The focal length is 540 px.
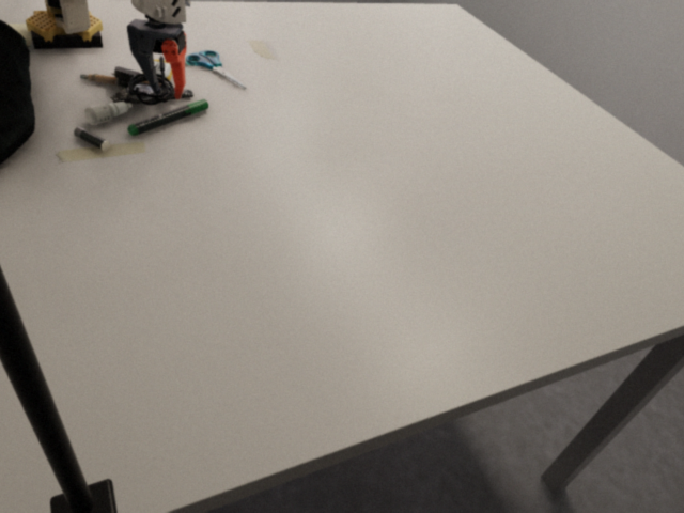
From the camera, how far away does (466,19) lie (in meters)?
1.285

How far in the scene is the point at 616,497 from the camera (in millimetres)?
1257

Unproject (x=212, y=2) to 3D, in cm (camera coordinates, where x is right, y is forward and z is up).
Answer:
(-26.6, 111.7, 52.1)

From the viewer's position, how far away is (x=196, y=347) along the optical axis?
0.500 m

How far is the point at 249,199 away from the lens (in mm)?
669

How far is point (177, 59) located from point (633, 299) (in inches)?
25.70

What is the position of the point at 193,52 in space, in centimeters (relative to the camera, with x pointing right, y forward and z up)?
(-25.5, 93.8, 35.1)

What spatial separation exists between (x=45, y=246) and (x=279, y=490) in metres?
0.806

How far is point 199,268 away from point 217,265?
0.019 m

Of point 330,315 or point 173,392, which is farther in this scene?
point 330,315

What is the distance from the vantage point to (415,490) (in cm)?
120.4

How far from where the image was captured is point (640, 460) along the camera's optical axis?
1340 millimetres

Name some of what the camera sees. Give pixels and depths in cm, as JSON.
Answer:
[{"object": "black coiled cord", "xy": [158, 96], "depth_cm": 76.8}, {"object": "marker", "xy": [175, 117], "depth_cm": 76.1}, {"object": "white dropper bottle", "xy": [100, 113], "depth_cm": 72.5}, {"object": "blue scissors", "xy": [214, 61], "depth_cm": 90.7}]

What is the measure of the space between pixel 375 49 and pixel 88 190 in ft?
2.149

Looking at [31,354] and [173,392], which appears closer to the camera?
[31,354]

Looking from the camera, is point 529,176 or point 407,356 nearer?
point 407,356

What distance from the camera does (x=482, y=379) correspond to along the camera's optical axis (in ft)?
1.704

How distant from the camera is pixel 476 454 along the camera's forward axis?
1.287 m
